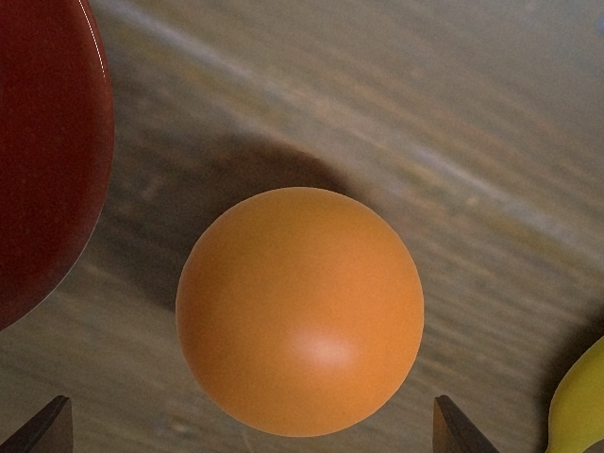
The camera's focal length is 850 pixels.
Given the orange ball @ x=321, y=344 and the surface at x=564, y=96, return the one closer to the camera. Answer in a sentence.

When the orange ball @ x=321, y=344 and the surface at x=564, y=96 are compared by distance to the camera, the closer is the orange ball @ x=321, y=344.

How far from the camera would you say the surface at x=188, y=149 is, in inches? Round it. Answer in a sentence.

The range from the camera to the surface at x=188, y=149 is 11 inches.

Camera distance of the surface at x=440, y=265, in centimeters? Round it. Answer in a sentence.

In this image, the depth of the surface at x=440, y=265 is roughly 30 centimeters.

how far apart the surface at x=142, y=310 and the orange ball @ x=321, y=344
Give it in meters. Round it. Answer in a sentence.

A straight line from the surface at x=142, y=310 to the orange ball @ x=321, y=344 would be 0.10 meters long.

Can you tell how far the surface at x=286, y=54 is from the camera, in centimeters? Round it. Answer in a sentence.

Along the camera's viewing axis, the surface at x=286, y=54 is 26 centimeters out.

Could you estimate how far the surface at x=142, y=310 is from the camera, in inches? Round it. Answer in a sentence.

The surface at x=142, y=310 appears at a camera distance of 12 inches.

